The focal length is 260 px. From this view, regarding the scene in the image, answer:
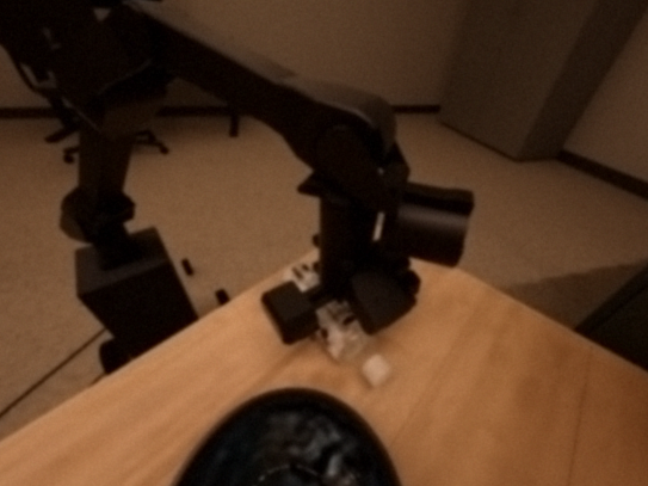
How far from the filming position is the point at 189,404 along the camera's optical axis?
1.042ft

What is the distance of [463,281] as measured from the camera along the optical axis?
0.478 meters

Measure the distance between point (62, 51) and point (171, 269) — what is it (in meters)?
0.375

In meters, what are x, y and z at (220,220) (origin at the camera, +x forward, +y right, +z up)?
(1.381, -0.544, 0.123)

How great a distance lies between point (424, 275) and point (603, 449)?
29.4 cm

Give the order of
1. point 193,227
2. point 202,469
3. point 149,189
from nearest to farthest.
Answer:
point 202,469
point 193,227
point 149,189

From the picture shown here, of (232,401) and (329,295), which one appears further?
(232,401)

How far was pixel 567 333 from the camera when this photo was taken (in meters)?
0.397

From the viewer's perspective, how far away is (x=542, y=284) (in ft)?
3.533

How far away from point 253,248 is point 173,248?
36.0cm

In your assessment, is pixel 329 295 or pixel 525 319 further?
pixel 525 319

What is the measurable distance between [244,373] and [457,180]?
1.948 meters

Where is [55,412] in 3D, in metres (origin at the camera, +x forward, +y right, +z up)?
(0.310, -0.308, -0.195)

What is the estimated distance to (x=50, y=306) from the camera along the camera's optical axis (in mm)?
953

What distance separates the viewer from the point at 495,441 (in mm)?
291

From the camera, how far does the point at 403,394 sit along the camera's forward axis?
0.327m

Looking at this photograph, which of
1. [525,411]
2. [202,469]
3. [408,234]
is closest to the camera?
[408,234]

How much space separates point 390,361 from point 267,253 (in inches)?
35.69

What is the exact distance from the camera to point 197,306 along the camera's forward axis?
3.162ft

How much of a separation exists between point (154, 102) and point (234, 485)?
0.399 metres

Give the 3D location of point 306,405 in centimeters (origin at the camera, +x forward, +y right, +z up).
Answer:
(28.5, -1.8, -17.7)

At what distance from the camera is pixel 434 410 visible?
31.4 cm

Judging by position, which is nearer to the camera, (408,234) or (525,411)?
(408,234)
